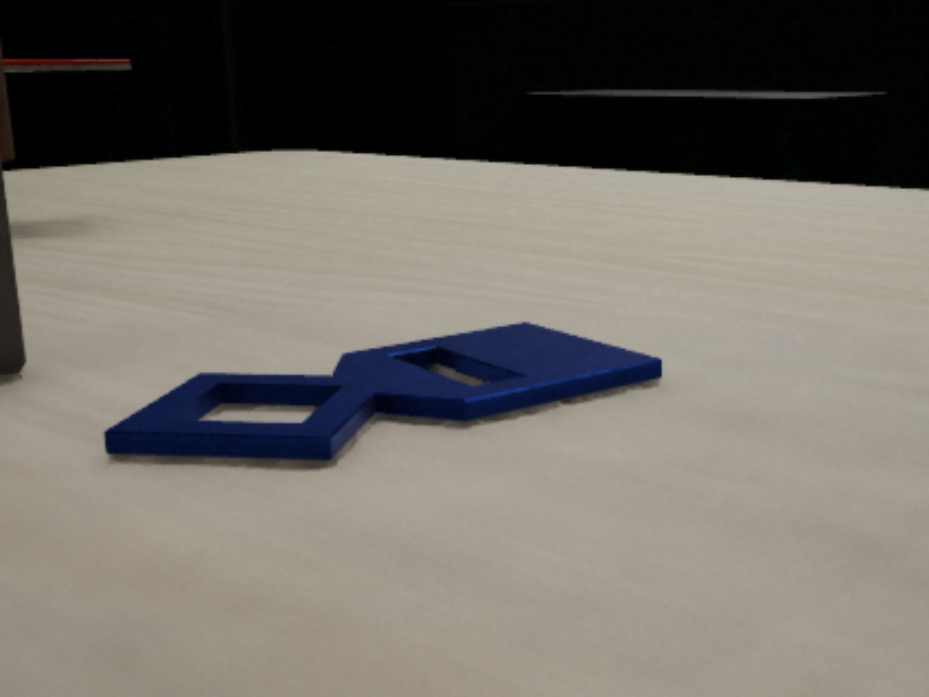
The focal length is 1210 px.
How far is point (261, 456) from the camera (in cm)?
14.5
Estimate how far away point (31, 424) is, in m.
0.162
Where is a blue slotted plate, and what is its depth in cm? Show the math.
Position in the image: (518, 375)
Edge pixels: (105, 441), (650, 355)
Size in the image = √((650 − 105)² + (441 − 355)²) = 552 px
Actual size ≈ 7.6 cm
Depth = focal length × actual size / size in the image = 1210 × 7.6 / 552 = 16.7 cm
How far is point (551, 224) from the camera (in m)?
0.348
